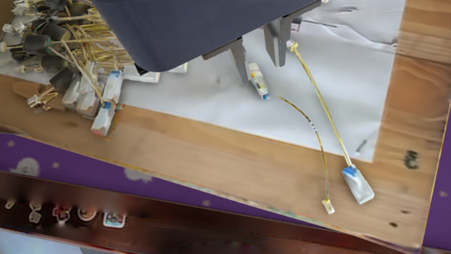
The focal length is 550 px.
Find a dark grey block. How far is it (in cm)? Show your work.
Location: (31, 46)
Edge pixels: (30, 53), (31, 34)
Span in the image = sqrt((31 - 30)^2 + (53 - 34)^2) = 19 px
Physical span ≈ 1.7 cm
Depth = focal length * physical span / span in the image = 550 * 1.7 / 19 = 49.2 cm
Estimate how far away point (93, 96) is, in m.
0.45
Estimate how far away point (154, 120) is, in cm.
44.8
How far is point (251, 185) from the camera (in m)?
0.41
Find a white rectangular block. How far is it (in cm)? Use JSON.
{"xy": [359, 182], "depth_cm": 39.5}
